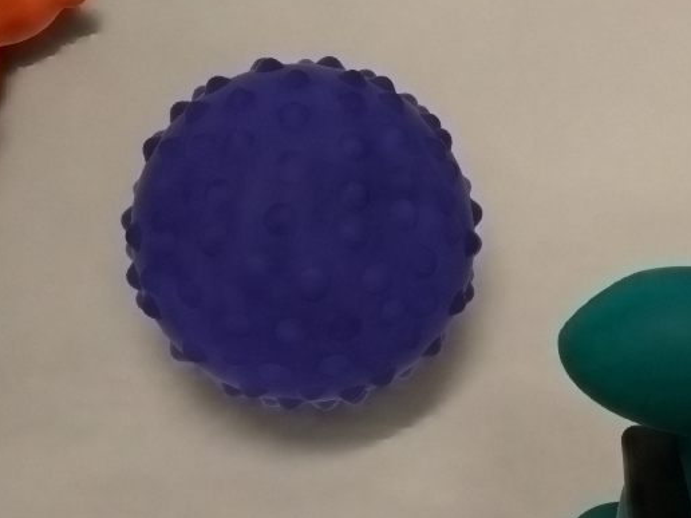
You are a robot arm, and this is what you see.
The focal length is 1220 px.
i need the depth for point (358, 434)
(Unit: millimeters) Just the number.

323

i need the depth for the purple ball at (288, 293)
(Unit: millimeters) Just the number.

271

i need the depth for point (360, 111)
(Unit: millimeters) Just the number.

282

